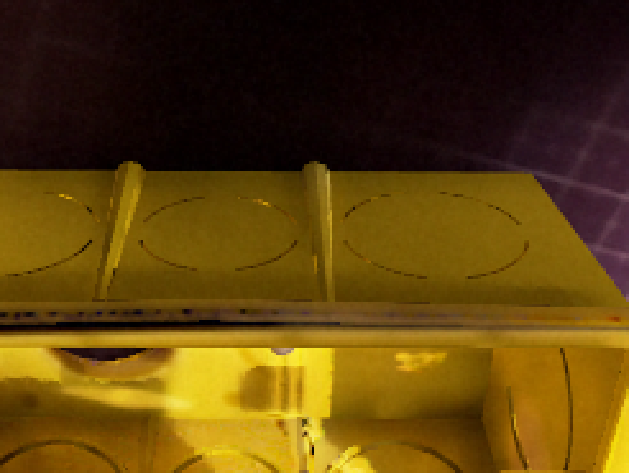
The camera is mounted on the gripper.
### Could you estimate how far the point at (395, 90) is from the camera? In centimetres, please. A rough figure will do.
16

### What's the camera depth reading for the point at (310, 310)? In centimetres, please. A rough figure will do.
12

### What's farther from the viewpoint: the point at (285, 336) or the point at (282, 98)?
point at (282, 98)

